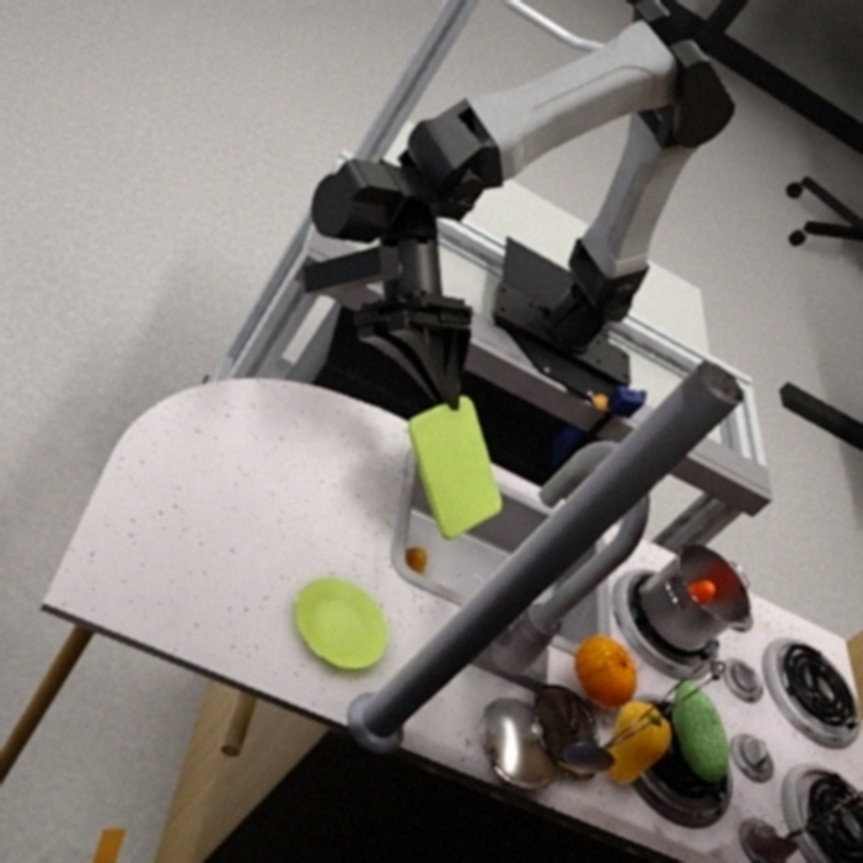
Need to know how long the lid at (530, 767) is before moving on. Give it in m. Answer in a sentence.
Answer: The span of the lid at (530, 767) along its longest direction is 0.086 meters.
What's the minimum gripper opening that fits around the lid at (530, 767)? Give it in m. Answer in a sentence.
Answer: The width of the lid at (530, 767) is 0.052 meters.
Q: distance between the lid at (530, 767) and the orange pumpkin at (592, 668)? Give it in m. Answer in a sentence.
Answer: Taking depth into account, the lid at (530, 767) and the orange pumpkin at (592, 668) are 0.121 meters apart.
